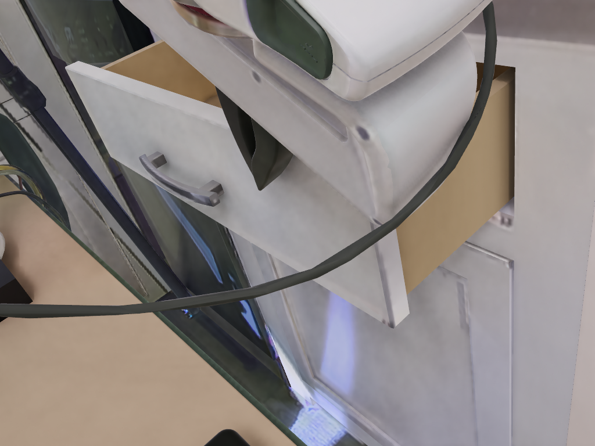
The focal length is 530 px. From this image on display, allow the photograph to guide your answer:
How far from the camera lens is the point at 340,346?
0.84 m

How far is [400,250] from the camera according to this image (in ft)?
1.11

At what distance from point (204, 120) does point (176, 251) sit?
897 mm

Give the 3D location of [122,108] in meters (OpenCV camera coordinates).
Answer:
(-0.173, -0.113, 0.525)

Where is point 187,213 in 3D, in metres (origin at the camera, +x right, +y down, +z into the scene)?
(-0.209, -0.017, 1.012)

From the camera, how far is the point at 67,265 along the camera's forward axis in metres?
0.39

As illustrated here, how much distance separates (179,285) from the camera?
133.3 cm

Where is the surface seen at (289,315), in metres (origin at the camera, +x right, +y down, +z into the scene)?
(-0.015, 0.161, 0.930)

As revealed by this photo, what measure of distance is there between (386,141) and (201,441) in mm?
172

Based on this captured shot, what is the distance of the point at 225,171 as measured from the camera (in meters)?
0.41

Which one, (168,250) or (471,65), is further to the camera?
(168,250)

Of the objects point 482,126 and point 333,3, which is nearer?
point 333,3

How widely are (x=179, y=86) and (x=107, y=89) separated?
0.530 feet

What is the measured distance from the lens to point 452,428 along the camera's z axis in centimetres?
70.2

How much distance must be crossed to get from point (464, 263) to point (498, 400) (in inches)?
7.33

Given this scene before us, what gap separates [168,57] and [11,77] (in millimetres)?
261

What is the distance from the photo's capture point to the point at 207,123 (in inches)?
15.38

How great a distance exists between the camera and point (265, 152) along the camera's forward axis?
28.5 centimetres

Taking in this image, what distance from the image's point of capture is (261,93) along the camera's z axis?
0.724ft

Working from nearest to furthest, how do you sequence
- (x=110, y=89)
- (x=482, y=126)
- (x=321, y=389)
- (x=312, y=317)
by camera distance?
(x=482, y=126), (x=110, y=89), (x=312, y=317), (x=321, y=389)

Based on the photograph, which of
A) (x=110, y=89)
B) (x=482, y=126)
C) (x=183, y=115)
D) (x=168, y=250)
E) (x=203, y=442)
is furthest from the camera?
(x=168, y=250)

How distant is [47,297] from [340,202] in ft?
0.70

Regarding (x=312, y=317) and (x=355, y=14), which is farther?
(x=312, y=317)
